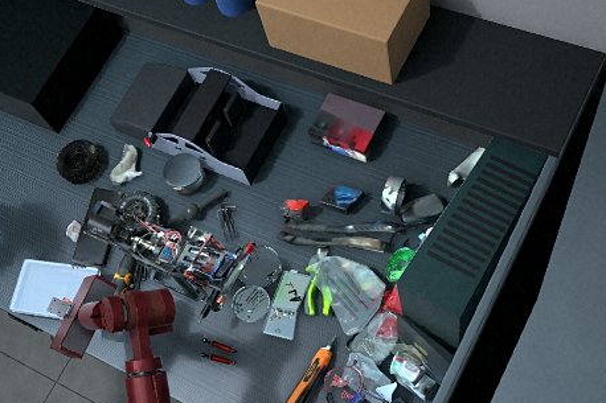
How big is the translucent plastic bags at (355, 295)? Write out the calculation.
True size ~ 14.3 cm
Opposite edges: (331, 256), (370, 318)
Size in pixels = sqrt((370 - 331)**2 + (318 - 256)**2) = 73 px
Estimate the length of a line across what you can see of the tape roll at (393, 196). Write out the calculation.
True size ~ 7.0 cm
Opposite edges: (388, 213), (398, 177)
Size in pixels = sqrt((398 - 388)**2 + (213 - 177)**2) = 37 px
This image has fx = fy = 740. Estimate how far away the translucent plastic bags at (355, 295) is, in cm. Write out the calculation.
Distance = focal length * true size / size in pixels = 740 * 14.3 / 73 = 145.0 cm
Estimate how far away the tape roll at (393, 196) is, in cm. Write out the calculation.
Distance = focal length * true size / size in pixels = 740 * 7.0 / 37 = 140.0 cm
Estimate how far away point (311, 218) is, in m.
1.477
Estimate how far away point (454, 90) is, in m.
1.112
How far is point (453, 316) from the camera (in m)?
1.061
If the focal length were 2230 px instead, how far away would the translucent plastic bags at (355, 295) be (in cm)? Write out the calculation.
Distance = focal length * true size / size in pixels = 2230 * 14.3 / 73 = 436.8 cm
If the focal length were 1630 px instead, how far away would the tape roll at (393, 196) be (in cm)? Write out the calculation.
Distance = focal length * true size / size in pixels = 1630 * 7.0 / 37 = 308.4 cm
